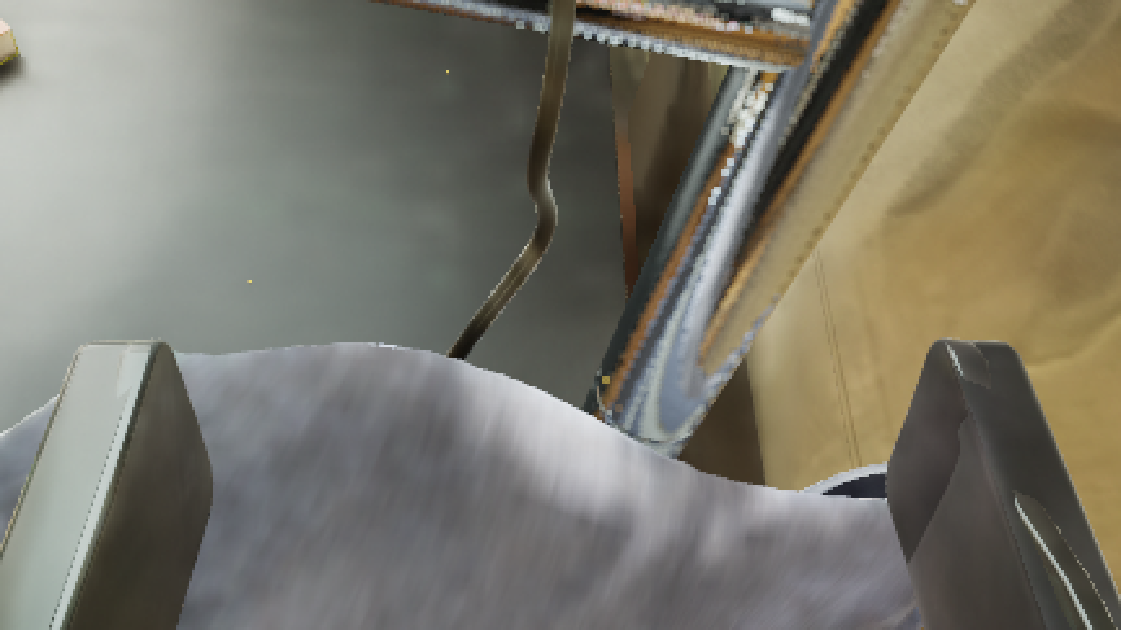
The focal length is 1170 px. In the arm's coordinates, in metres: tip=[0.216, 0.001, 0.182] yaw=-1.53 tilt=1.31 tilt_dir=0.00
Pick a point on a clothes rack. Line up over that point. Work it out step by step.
Clothes rack: at (753, 213)
Where the gripper would land: (461, 623)
Error right in the picture ~ 0.038 m
Error up in the picture ~ 0.049 m
Picture right, in the arm's axes = (cos(yaw), sin(yaw)) = (cos(-1.53), sin(-1.53)) = (0.041, -0.999)
Picture up, in the arm's axes = (-sin(yaw), cos(yaw)) = (0.999, 0.041)
Move = error right * picture right + error up * picture up = 0.038 * (0.041, -0.999) + 0.049 * (0.999, 0.041) = (0.051, -0.036) m
Goal = tip + move = (0.216, 0.001) + (0.051, -0.036) = (0.267, -0.035) m
Distance to move = sqrt(0.051**2 + (-0.036)**2) = 0.062 m
Already lined up (within 0.02 m)? 0.062 >= 0.02, so no
